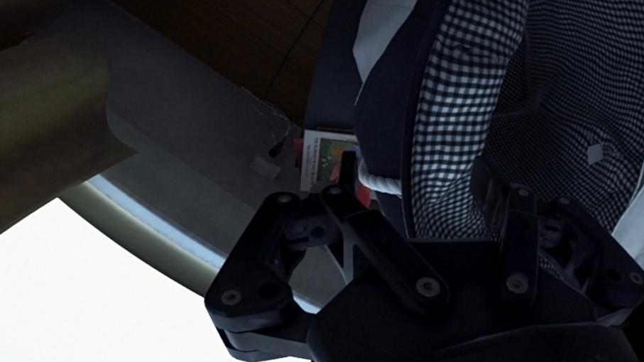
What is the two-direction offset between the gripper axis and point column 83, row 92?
left by 34.4 cm; up by 4.1 cm
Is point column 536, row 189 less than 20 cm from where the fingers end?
nope
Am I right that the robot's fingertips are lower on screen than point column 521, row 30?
yep
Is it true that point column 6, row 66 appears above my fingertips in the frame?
yep
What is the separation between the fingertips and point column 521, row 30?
about 13.2 cm
